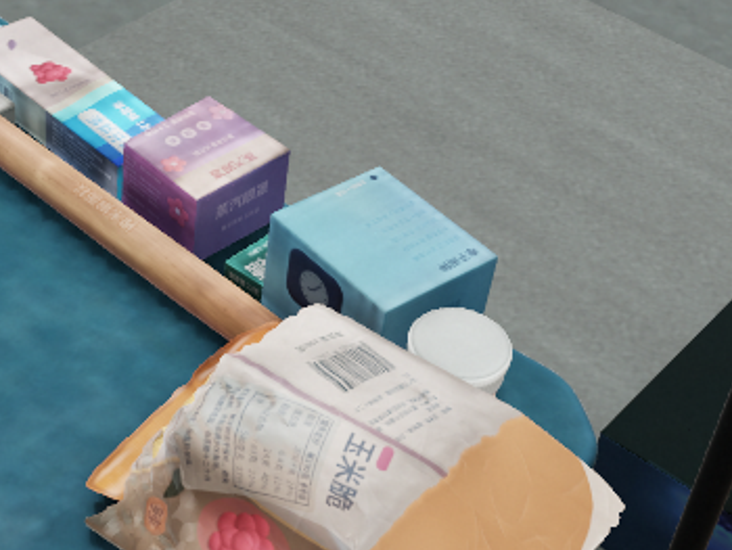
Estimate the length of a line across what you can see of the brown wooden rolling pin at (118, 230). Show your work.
Actual size ~ 2.5 cm
Opposite edges: (106, 248), (133, 211)
Size in the image = sqrt((133 - 106)**2 + (248 - 211)**2) = 46 px
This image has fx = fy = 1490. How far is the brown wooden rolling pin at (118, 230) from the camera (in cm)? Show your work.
Distance = focal length * actual size / size in the image = 1490 * 2.5 / 46 = 81.0 cm
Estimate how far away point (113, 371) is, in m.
0.757
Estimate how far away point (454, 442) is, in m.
0.635
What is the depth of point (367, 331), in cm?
68.4
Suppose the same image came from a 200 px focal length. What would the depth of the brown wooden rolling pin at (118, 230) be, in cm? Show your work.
Distance = focal length * actual size / size in the image = 200 * 2.5 / 46 = 10.9 cm
